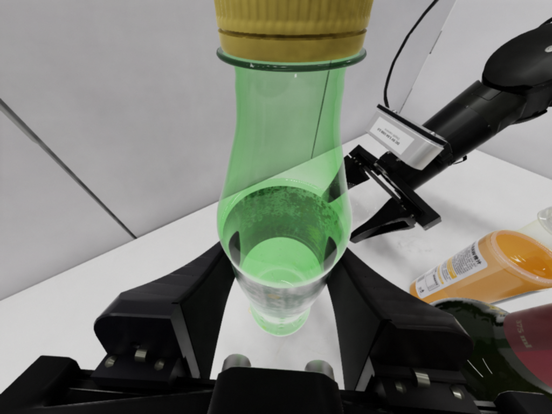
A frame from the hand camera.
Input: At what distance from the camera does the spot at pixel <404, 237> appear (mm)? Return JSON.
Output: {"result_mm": 327}
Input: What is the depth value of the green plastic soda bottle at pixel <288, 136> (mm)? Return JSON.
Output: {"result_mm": 44}
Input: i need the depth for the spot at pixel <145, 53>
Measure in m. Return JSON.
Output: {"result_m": 0.19}
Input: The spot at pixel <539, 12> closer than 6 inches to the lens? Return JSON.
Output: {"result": false}
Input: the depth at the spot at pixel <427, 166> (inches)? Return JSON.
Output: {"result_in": 8}
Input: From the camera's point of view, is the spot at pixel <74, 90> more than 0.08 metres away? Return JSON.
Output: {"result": true}
